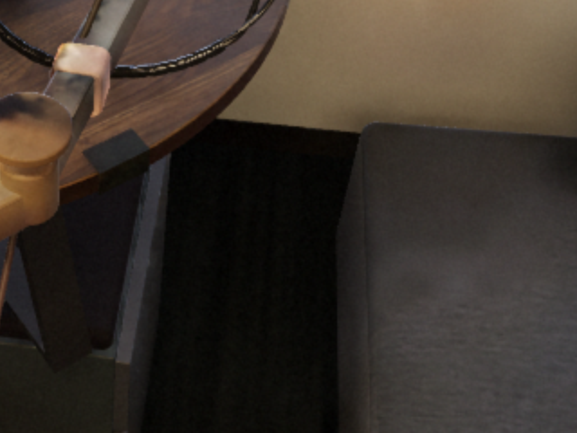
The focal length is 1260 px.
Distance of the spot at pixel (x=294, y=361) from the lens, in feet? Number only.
7.0
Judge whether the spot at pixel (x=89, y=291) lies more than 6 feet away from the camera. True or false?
False
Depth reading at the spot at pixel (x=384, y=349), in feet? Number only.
5.7
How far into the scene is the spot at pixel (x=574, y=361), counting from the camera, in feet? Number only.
5.8
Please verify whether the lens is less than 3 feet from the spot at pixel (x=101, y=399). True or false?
False
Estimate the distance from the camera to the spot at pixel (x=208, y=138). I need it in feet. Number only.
7.9
